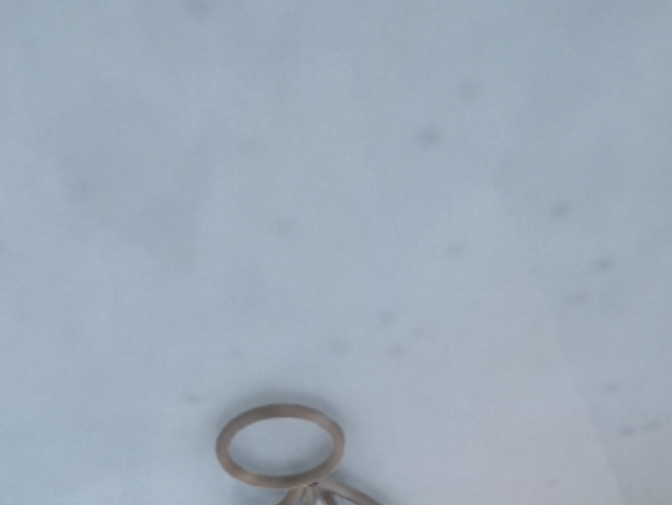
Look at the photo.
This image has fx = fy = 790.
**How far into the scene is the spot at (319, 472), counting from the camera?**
0.123 metres.

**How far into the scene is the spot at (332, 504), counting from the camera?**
0.129 metres.

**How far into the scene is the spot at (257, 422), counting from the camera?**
0.114 metres.

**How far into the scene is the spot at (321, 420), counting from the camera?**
0.115 metres.

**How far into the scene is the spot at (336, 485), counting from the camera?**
0.126 metres.

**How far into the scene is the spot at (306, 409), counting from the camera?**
0.114 metres.

